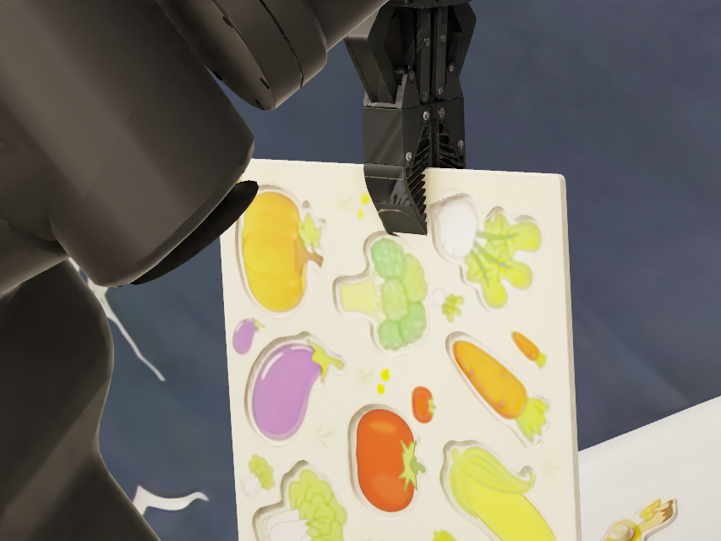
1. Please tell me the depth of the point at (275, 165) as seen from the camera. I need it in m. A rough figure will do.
Looking through the camera, the point at (275, 165) is about 1.7 meters away.
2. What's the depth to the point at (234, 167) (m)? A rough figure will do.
The point at (234, 167) has a depth from the camera of 1.2 meters.
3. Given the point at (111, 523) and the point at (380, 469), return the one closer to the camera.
Measured from the camera, the closer of the point at (111, 523) and the point at (380, 469) is the point at (111, 523).
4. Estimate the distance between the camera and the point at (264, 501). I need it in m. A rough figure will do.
Looking through the camera, the point at (264, 501) is about 1.8 meters away.
